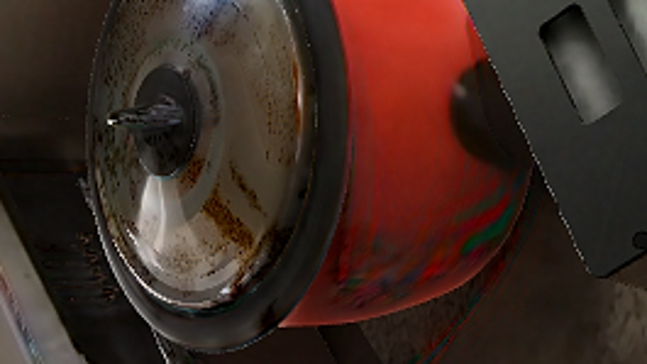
How much further away from here is pixel (10, 228) than pixel (582, 208) (cm)?
Answer:
60.6 cm
How much further away from here is pixel (362, 130) than pixel (614, 32) (cm)?
Answer:
41.1 cm
What distance is pixel (157, 316) from the camera at (cm)?
Answer:
99.2 cm
